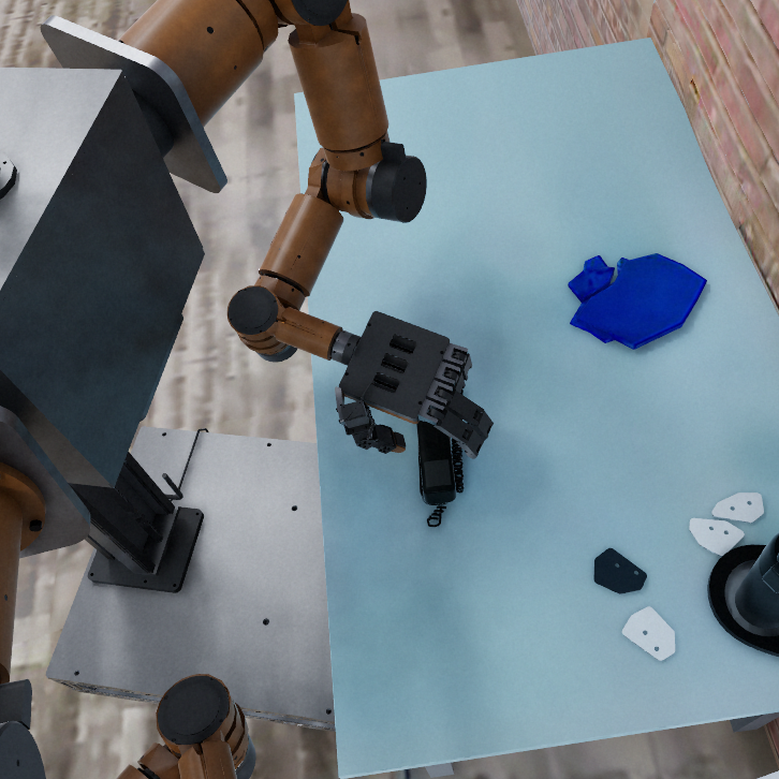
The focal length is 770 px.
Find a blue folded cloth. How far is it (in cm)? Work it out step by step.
Pixel: (633, 311)
Endpoints: (581, 272), (683, 323)
Apparent size = sqrt((683 - 581)^2 + (323 - 272)^2) = 114 px
True size ≈ 19.8 cm
Distance from the camera = focal length * true size / apparent size = 770 * 19.8 / 114 = 133.7 cm
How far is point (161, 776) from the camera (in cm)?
77.1
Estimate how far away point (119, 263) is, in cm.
78.5
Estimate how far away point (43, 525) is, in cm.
68.4
